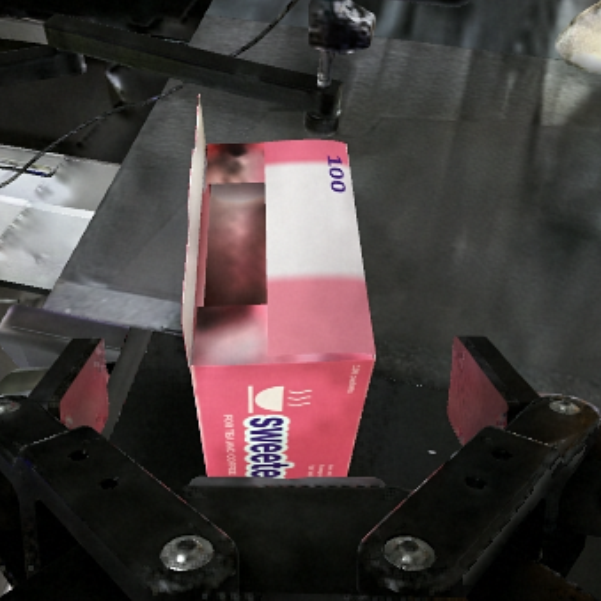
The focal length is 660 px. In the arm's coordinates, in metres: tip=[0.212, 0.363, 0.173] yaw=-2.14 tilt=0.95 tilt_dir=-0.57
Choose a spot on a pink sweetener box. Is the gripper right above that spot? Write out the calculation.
Pink sweetener box: at (293, 374)
Going straight down, the gripper lands at: (271, 569)
Gap right in the image ≈ 0.007 m
Gap up in the image ≈ 0.030 m
Image right, in the arm's axes = (cos(yaw), sin(yaw)) = (cos(-2.14), sin(-2.14)) = (-0.539, -0.842)
Image up, in the arm's axes = (-sin(yaw), cos(yaw)) = (0.842, -0.539)
Move = gap right * image right + gap up * image up = 0.007 * (-0.539, -0.842) + 0.030 * (0.842, -0.539) = (0.021, -0.022) m
Target = tip + move = (0.212, 0.363) + (0.021, -0.022) = (0.233, 0.341) m
Distance to move = sqrt(0.021^2 + (-0.022)^2) = 0.030 m
Lined up (within 0.02 m)? 0.030 >= 0.02, so no
